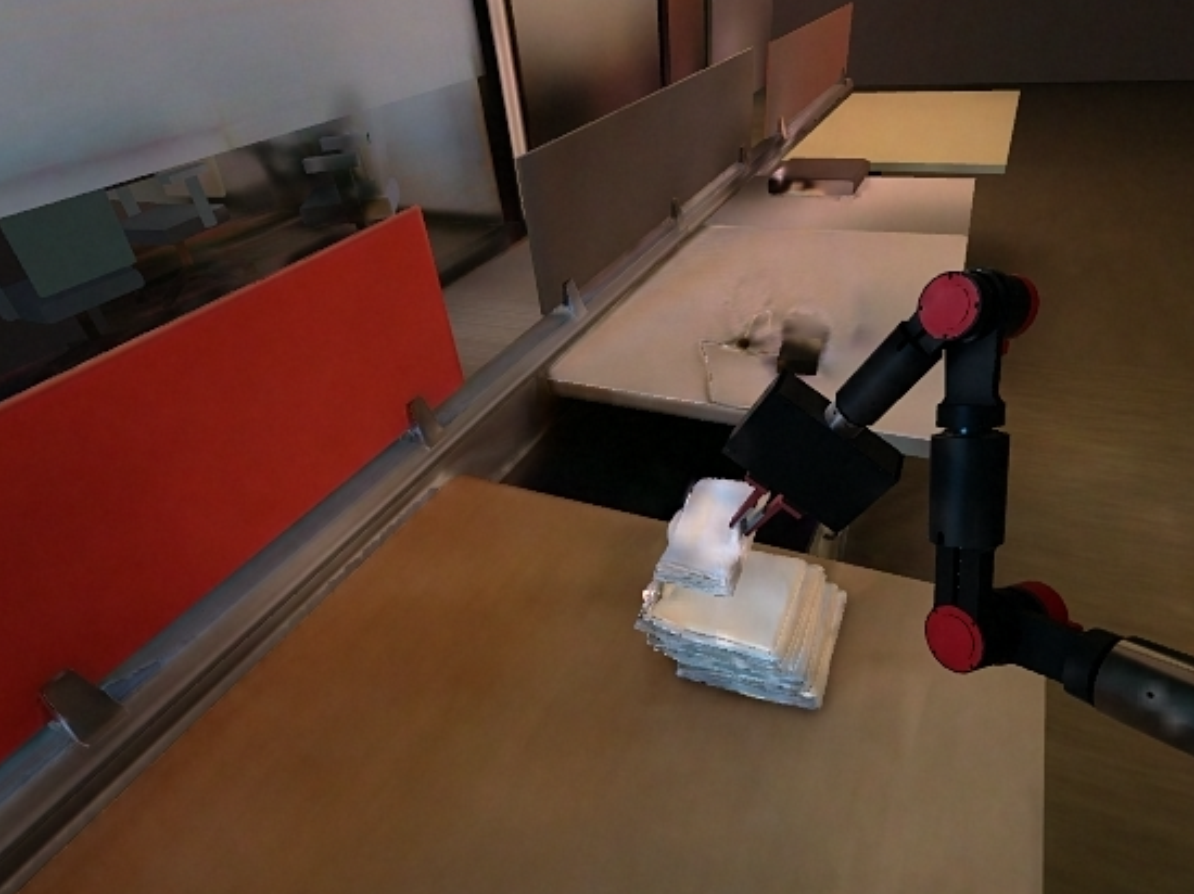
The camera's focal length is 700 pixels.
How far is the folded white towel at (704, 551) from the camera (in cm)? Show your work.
Real size: about 8.8 cm
Edges: (668, 537), (742, 566)
Apparent size = sqrt((742 - 668)^2 + (566 - 537)^2) = 79 px
Depth = focal length * real size / apparent size = 700 * 8.8 / 79 = 78.0 cm
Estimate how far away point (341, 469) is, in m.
1.057
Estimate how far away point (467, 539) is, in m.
1.064
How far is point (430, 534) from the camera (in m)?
1.078
